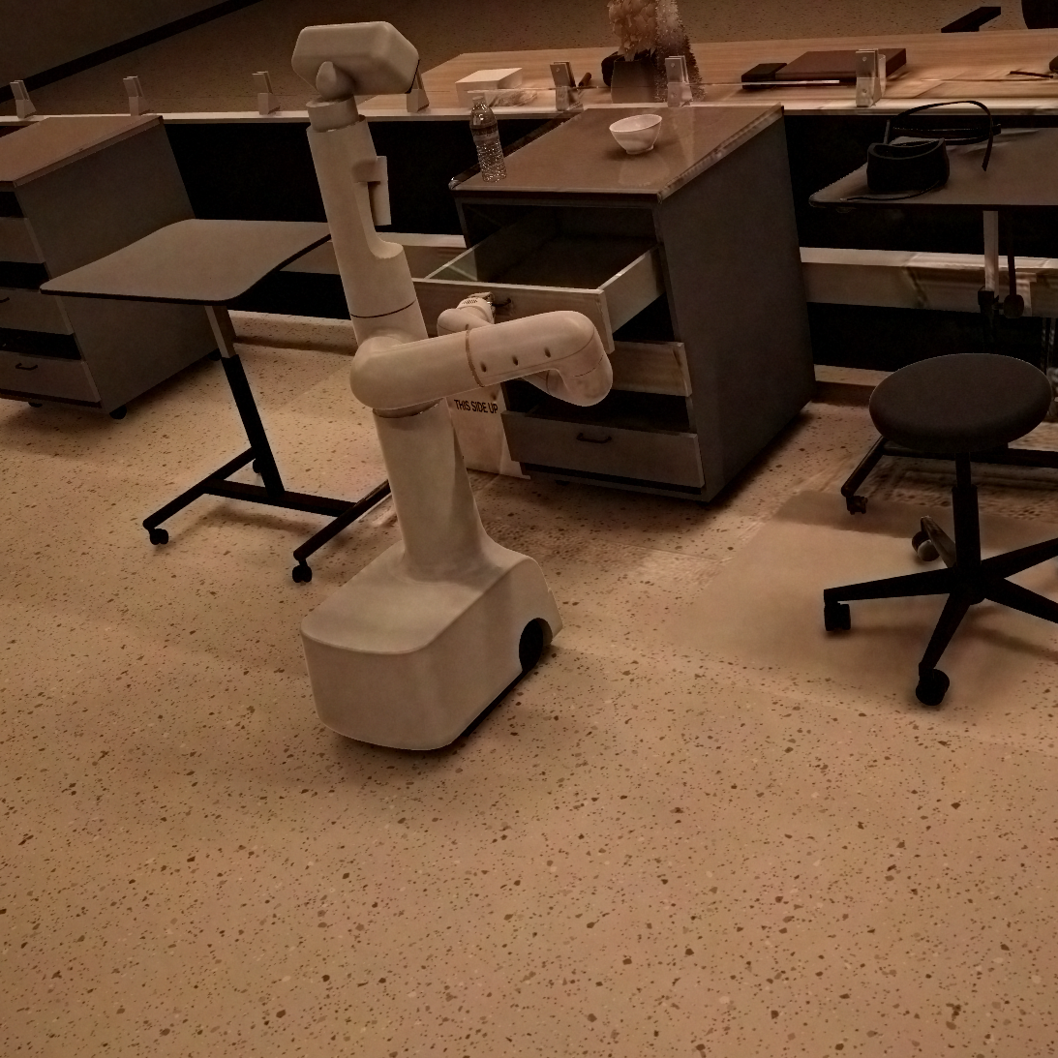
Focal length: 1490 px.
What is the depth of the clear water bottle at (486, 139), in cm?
344.2
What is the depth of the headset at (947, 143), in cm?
329.9
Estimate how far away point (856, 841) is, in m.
2.754
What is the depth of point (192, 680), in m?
3.641
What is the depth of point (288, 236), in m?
3.851
